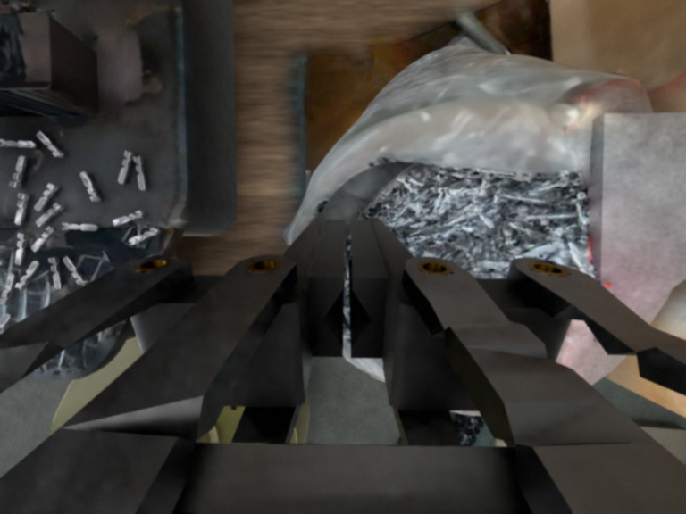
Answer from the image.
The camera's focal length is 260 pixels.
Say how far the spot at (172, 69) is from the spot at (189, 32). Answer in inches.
around 0.9 inches
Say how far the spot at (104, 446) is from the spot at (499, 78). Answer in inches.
around 6.6 inches
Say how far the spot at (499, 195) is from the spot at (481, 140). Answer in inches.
around 1.2 inches
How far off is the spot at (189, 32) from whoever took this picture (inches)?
around 5.4 inches
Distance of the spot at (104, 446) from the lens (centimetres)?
around 1.7 centimetres
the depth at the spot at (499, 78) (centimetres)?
around 12.1 centimetres
